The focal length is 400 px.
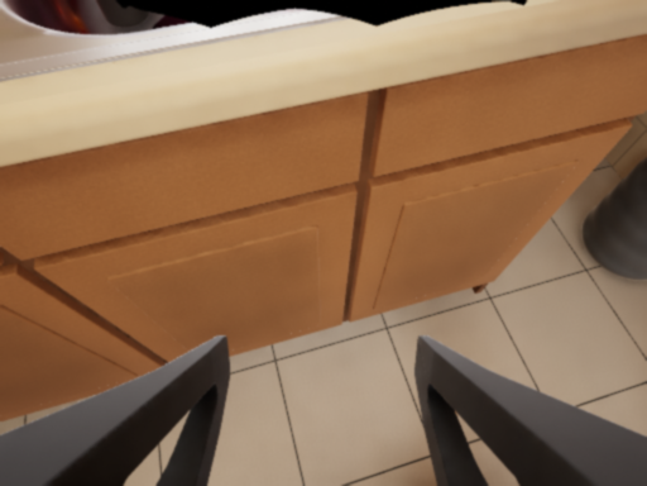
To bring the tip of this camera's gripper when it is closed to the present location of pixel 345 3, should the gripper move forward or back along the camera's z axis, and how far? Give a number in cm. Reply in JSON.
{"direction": "back", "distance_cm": 10.6}

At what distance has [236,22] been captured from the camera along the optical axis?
1.152 ft

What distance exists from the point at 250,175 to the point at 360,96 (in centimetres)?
14.2

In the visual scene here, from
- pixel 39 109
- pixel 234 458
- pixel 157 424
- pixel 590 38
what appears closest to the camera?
pixel 157 424

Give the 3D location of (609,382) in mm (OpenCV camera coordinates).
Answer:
(747, 365, 1055)

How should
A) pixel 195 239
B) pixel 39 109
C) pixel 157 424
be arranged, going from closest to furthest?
pixel 157 424, pixel 39 109, pixel 195 239

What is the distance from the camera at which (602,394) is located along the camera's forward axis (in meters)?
1.041

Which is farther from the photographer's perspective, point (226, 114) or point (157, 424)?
point (226, 114)

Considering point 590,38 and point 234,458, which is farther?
point 234,458

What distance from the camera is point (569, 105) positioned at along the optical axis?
0.496 metres

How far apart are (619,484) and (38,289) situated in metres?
0.606

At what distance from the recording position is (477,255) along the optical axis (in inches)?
33.09

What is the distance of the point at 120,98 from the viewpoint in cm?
30.3

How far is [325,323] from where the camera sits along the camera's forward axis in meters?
0.955

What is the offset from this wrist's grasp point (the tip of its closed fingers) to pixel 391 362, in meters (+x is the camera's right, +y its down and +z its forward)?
(0.182, 0.287, 0.961)

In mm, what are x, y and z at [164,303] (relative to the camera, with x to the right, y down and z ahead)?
(-246, 93, 627)

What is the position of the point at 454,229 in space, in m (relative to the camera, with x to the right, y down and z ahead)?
(0.227, -0.023, 0.701)

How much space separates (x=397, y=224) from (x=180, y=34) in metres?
0.405

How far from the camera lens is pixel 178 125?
327mm

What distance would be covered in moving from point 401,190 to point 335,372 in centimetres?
66.8

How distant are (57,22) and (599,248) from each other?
53.58 inches

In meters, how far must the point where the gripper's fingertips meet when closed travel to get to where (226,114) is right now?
0.263

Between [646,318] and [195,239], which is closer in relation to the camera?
[195,239]

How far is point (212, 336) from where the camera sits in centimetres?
80.6

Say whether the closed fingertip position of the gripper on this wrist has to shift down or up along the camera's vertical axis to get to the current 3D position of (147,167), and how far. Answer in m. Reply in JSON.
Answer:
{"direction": "up", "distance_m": 0.106}

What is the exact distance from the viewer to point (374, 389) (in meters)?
1.049

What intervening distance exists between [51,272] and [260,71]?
368 mm
